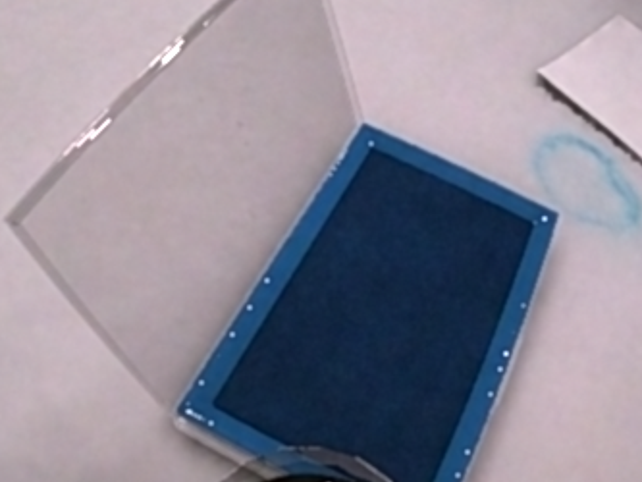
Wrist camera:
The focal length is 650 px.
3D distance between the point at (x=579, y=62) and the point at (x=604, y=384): 7.0 in
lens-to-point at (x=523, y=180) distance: 10.4 in
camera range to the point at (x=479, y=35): 12.5 in
